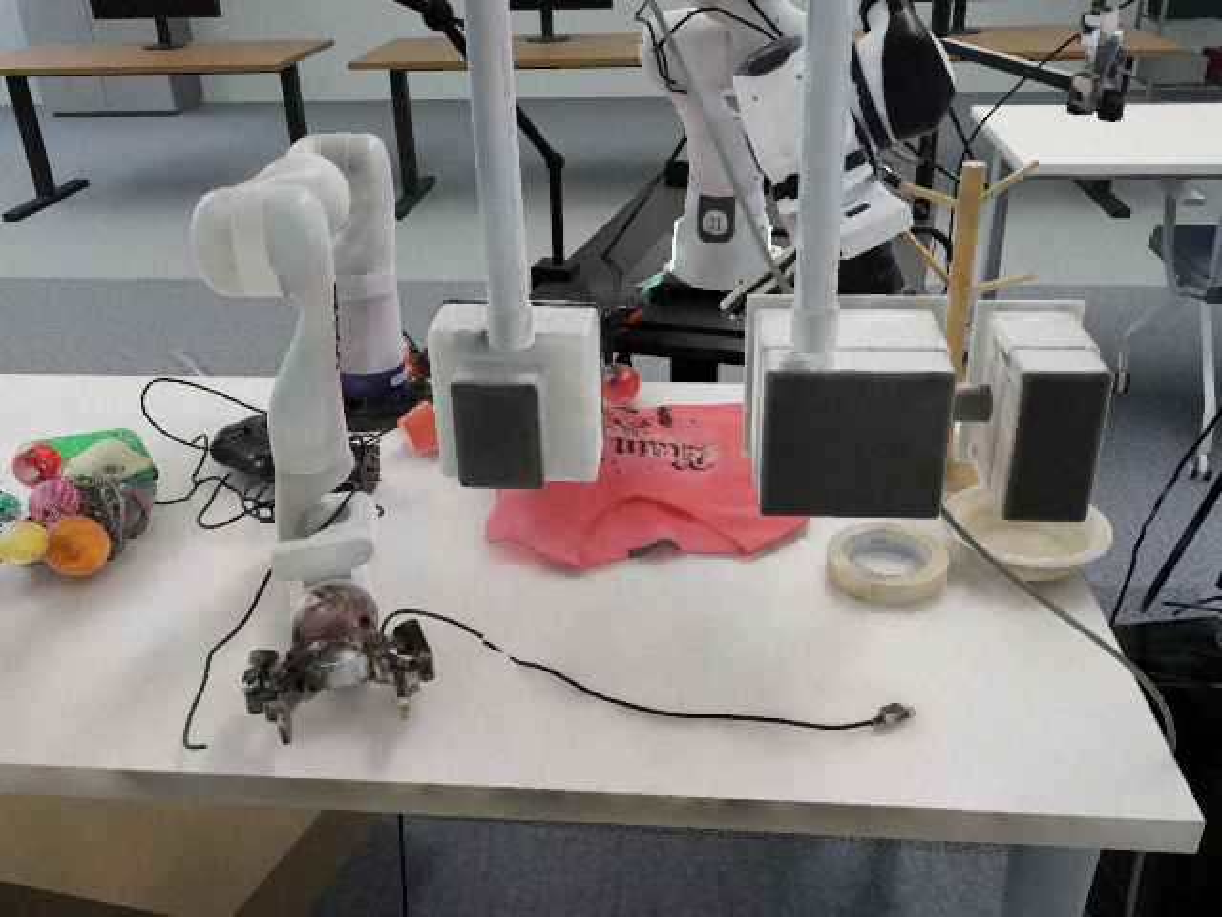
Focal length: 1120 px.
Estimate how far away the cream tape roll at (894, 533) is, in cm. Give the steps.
Real size ≈ 11.5 cm
Edges: (827, 563), (948, 563)
Size in pixels = 948 − 827 = 121 px
Distance = focal length × real size ÷ size in pixels = 1120 × 11.5 ÷ 121 = 106.4 cm
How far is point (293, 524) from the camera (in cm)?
108.7
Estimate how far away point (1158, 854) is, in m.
1.445
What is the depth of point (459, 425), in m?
0.662
